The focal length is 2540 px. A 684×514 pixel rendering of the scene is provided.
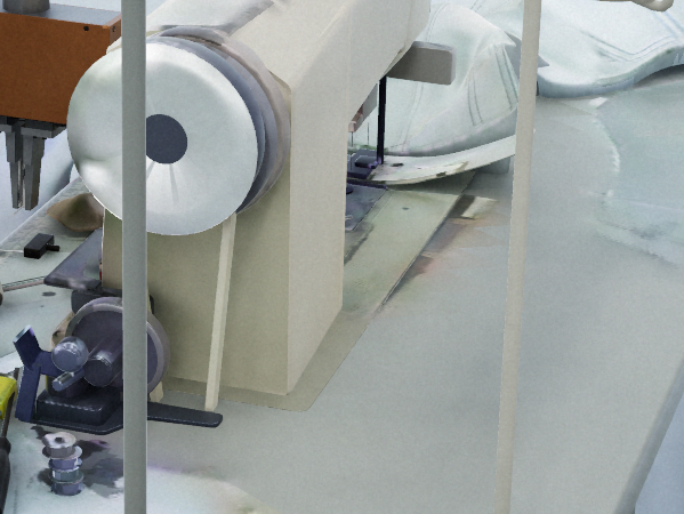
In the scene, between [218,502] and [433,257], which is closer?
[218,502]

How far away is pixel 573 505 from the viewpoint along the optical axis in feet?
5.425

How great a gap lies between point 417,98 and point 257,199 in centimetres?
56.9

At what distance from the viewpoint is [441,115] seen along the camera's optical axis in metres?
2.203

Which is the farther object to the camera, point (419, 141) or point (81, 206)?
point (419, 141)

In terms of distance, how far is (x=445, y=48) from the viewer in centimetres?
213.0

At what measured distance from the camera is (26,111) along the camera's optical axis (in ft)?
6.451

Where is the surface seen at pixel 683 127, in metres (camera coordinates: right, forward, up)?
(0.308, 2.292, 0.117)

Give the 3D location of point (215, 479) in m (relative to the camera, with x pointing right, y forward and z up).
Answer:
(-0.083, 1.671, -0.146)

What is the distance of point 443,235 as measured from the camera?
205.0cm

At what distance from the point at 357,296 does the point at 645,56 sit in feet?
1.862

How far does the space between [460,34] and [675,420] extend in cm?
97.8

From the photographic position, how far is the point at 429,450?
171.6cm

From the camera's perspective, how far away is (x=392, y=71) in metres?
2.148

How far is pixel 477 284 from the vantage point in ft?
6.447

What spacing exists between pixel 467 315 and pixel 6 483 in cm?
43.1

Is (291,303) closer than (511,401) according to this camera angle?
No

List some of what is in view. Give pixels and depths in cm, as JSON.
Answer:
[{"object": "dark bobbin winder", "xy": [71, 387], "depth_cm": 173.4}, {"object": "silver bobbin", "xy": [54, 449], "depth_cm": 163.1}, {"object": "black pronged block", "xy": [41, 245], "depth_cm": 198.9}]
